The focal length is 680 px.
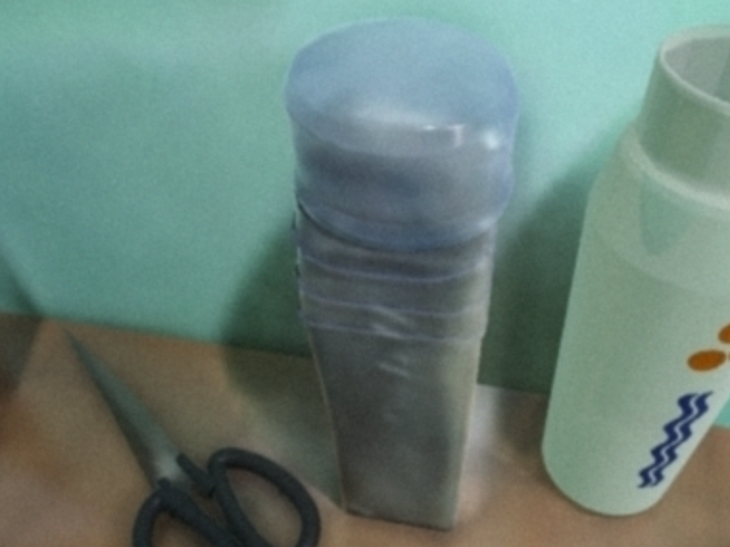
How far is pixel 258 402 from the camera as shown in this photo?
0.361 meters

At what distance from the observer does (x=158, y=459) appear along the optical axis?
33.0 cm

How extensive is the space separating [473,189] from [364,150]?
3.4cm

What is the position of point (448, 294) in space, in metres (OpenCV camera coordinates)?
(0.026, 0.007, 0.205)

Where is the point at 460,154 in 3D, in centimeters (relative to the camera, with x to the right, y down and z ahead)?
(2.6, -3.0, 17.9)

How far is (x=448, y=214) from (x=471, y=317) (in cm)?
3.8

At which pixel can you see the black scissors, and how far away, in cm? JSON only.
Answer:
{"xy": [160, 469], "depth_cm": 32.5}

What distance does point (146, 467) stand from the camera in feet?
1.072

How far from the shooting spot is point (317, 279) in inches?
8.31

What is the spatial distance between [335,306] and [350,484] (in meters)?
0.109

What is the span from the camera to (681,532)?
28.9cm

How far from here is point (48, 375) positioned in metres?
0.383

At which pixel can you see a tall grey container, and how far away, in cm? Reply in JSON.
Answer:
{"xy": [381, 327], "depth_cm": 21.7}

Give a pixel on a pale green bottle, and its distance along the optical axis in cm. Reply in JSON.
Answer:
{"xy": [619, 363], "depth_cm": 23.3}

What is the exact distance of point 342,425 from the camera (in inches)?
10.15

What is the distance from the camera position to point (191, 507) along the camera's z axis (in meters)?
0.305

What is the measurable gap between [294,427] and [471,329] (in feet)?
0.534
